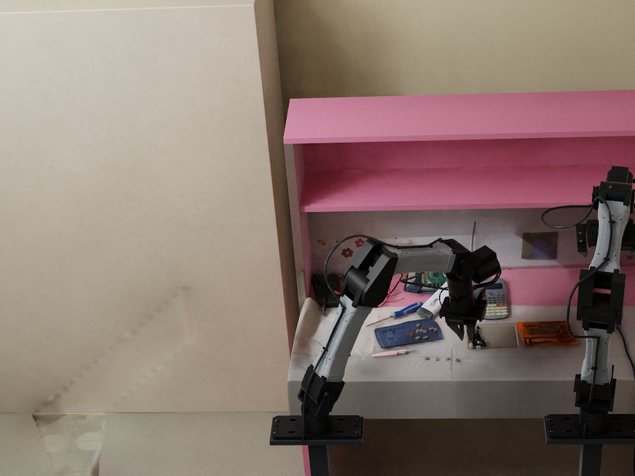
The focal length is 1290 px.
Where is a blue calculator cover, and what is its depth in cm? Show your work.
Position in the image: (399, 338)
Opposite edges: (375, 338), (440, 327)
Size in the image = √((440 - 375)² + (338 - 327)²) = 66 px
Physical size ≈ 16.3 cm
Distance from the camera = focal length · physical size / size in the image = 1290 · 16.3 / 66 = 318.6 cm
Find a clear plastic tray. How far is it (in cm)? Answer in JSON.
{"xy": [505, 339], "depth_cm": 315.7}
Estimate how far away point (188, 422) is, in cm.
381.3
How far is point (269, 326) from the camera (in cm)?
363.5
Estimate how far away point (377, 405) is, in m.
3.109
